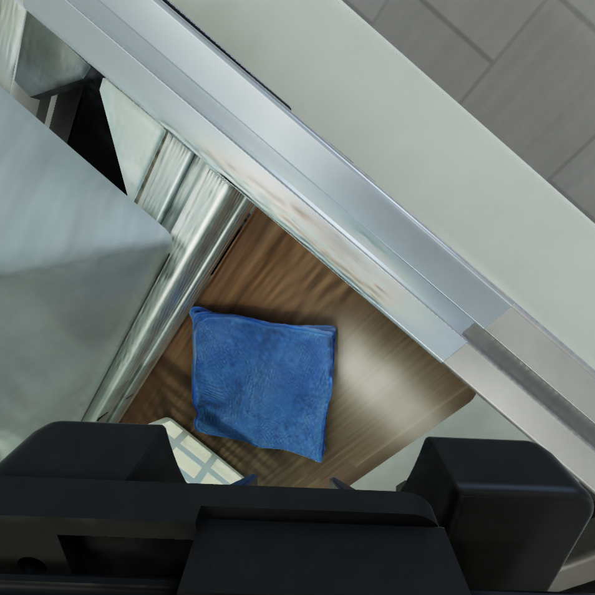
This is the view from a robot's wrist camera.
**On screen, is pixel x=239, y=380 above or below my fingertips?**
above

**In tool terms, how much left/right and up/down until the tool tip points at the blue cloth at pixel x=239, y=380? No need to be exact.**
left by 4 cm, up by 1 cm

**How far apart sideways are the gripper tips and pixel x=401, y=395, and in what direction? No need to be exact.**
right by 7 cm

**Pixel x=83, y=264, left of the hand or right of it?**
left

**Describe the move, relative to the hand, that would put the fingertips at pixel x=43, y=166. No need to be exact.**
left by 10 cm, up by 14 cm, forward by 4 cm

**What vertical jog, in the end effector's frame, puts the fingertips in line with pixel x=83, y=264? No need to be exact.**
up by 10 cm

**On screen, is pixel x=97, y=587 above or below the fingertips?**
below

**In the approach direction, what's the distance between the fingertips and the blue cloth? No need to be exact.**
8 cm

